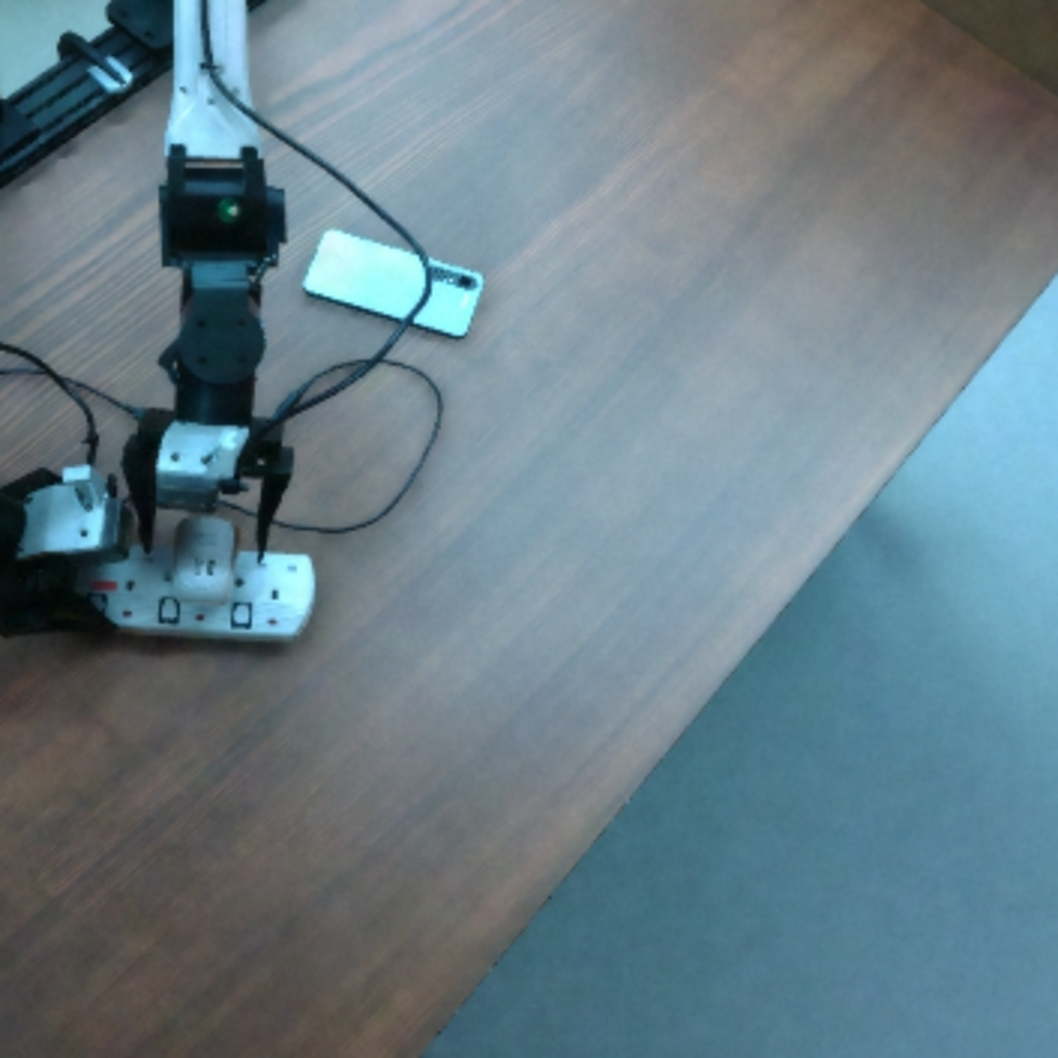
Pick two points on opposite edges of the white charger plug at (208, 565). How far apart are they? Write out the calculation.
Real span ≈ 6.9 cm
Edge pixels: (208, 515), (208, 604)
Apparent span = 604 - 515 = 89 px
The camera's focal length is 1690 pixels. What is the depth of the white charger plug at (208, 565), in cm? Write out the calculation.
Depth = focal length * real span / apparent span = 1690 * 6.9 / 89 = 131.0 cm
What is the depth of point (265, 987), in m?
1.18
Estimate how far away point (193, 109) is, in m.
1.15
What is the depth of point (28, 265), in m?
1.42
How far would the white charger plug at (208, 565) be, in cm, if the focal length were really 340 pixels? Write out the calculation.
Depth = focal length * real span / apparent span = 340 * 6.9 / 89 = 26.4 cm
